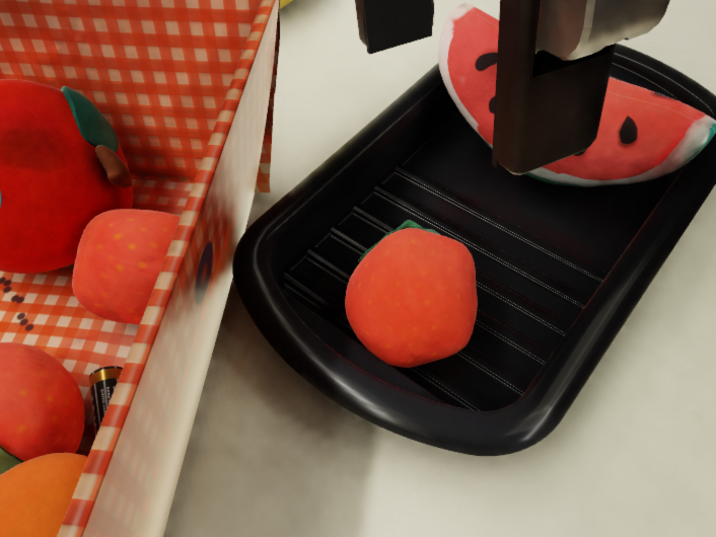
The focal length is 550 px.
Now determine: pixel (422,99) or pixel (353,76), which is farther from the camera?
Pixel (353,76)
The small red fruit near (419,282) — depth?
7.9 inches
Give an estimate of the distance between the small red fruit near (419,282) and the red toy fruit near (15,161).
6.3 inches
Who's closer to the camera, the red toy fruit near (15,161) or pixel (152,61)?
The red toy fruit near (15,161)
